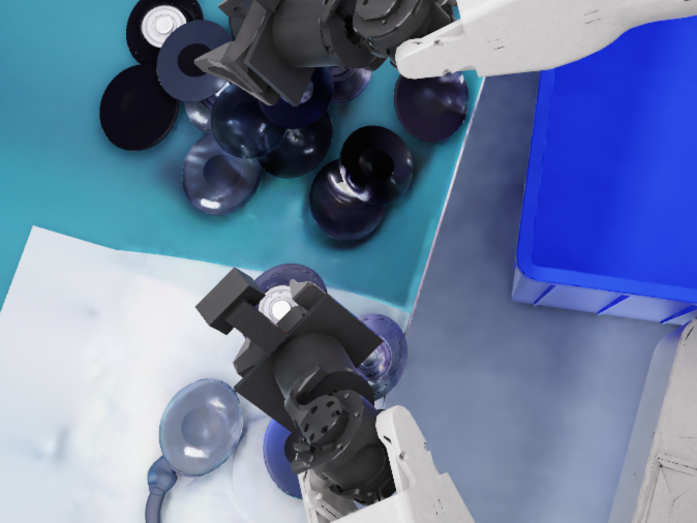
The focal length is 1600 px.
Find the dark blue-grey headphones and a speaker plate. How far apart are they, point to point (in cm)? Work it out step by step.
Dark blue-grey headphones: pixel (193, 437), depth ≈ 136.2 cm
Speaker plate: pixel (128, 106), depth ≈ 143.4 cm
Difference across the image ≈ 29.3 cm
Depth difference = 143.4 - 136.2 = 7.2 cm
Distance = √(difference across the image² + depth difference²) = √(29.3² + 7.2²) = 30.2 cm
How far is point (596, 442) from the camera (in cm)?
209.8
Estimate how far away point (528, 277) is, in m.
1.79
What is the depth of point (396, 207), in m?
1.45
